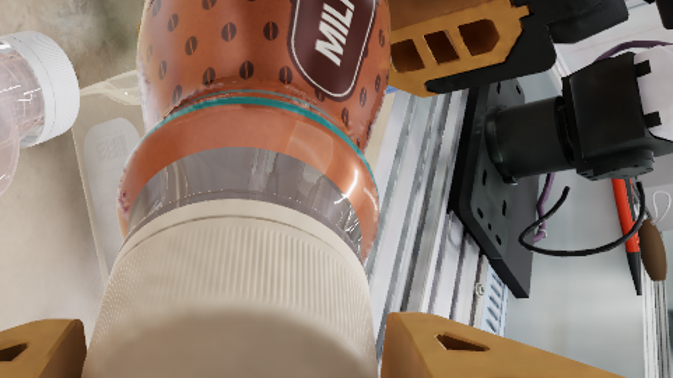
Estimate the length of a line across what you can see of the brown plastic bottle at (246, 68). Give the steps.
Physical size ≈ 5.1 cm
Endpoints: (137, 60), (388, 80)
Size in pixels = √((388 − 137)² + (80 − 60)²) = 252 px
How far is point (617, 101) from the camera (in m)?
0.513
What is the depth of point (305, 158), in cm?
9.9
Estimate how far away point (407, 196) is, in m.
0.538
